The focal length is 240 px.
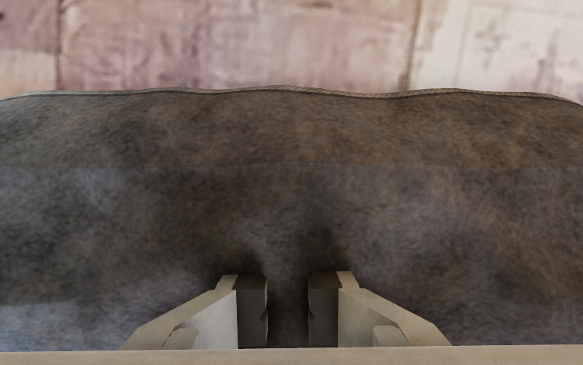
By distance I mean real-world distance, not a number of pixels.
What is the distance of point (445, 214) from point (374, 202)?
2.2 centimetres

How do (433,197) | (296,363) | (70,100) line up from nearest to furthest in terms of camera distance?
1. (296,363)
2. (433,197)
3. (70,100)

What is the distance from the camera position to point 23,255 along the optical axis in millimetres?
73

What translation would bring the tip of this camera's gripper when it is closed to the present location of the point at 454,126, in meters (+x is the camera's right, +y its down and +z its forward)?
(0.062, -0.058, 0.001)

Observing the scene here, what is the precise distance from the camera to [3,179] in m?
0.077

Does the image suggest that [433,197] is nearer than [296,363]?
No

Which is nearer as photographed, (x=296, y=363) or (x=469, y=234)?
(x=296, y=363)

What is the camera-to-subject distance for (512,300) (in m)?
0.073

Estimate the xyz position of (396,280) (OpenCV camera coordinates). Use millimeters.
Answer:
(34, 32, 78)

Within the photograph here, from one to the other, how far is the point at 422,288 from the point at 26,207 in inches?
5.08

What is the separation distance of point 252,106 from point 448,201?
70mm

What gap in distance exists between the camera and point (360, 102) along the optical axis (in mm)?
90

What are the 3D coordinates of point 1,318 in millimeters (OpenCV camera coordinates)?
(-85, 40, 71)

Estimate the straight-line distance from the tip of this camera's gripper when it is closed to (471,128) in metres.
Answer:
0.088

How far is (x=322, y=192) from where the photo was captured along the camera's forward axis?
7.3 centimetres

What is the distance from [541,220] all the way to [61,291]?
0.153 meters

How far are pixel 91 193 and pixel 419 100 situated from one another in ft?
0.397

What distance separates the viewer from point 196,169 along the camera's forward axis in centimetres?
7.6

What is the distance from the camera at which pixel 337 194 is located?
0.074 m

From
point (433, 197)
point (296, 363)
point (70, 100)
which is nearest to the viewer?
point (296, 363)

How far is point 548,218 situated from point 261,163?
0.313 ft

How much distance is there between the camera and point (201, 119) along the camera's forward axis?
8.1cm

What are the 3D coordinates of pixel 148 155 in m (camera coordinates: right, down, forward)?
(-0.046, -0.009, 0.078)

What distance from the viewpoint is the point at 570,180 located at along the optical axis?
80 millimetres

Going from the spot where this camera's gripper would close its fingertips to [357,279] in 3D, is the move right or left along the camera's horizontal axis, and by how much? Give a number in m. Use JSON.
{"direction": "right", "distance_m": 0.023}
